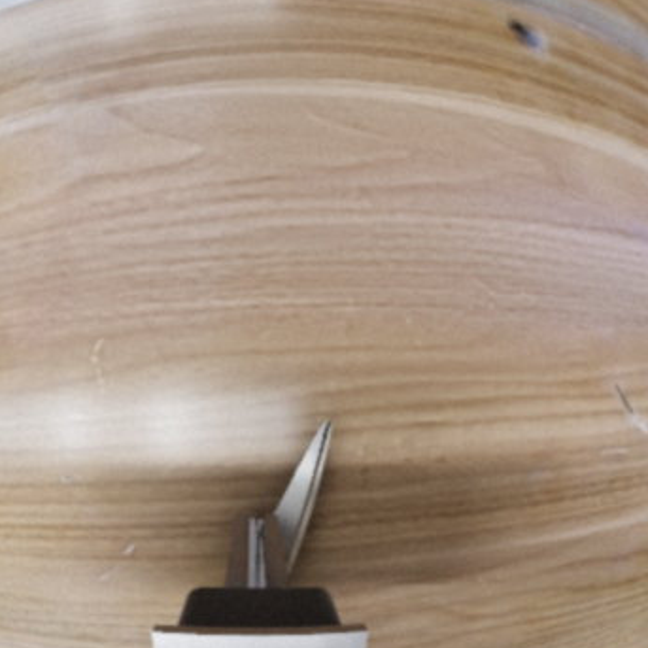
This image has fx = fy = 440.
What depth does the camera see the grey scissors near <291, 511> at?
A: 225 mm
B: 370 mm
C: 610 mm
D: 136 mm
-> D
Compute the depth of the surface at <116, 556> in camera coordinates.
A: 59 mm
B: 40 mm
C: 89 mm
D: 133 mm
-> D
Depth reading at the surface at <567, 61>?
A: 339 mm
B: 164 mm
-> B
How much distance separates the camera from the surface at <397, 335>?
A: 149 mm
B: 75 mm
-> A
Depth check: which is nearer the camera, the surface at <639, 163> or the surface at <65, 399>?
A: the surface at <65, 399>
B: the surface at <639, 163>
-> A
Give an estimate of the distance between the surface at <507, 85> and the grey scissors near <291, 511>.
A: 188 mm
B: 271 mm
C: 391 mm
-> A
